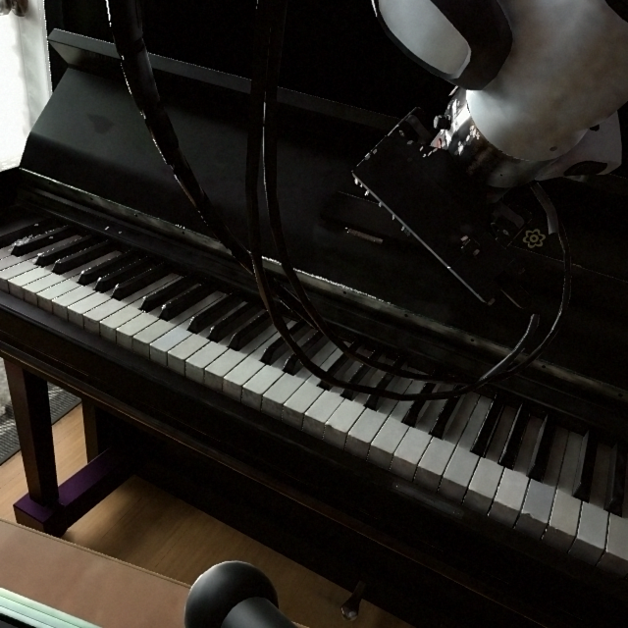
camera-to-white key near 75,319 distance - 71.0 centimeters
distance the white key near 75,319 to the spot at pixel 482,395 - 46.5 centimeters
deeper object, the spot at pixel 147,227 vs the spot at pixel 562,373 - The spot at pixel 147,227
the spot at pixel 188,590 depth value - 44.6 centimeters
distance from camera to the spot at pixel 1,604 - 38.1 centimeters
